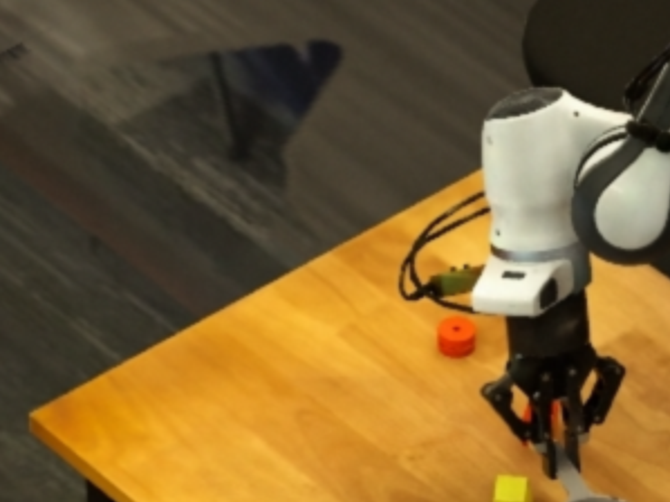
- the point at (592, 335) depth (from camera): 4.72 meters
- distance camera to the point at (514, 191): 4.36 meters
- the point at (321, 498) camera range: 4.54 meters
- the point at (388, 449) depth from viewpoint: 4.59 meters
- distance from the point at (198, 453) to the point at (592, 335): 0.41 meters
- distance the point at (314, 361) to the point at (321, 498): 0.19 meters
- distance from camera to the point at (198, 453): 4.58 meters
